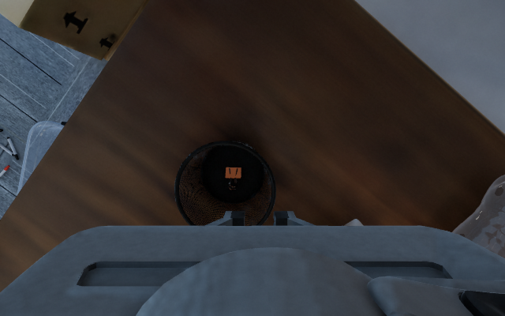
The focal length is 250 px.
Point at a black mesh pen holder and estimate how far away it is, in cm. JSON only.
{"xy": [221, 149], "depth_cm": 31.7}
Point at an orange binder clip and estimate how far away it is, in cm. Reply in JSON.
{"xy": [236, 174], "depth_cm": 31.4}
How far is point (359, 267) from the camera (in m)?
0.10
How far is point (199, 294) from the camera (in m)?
0.05
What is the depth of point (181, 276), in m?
0.06
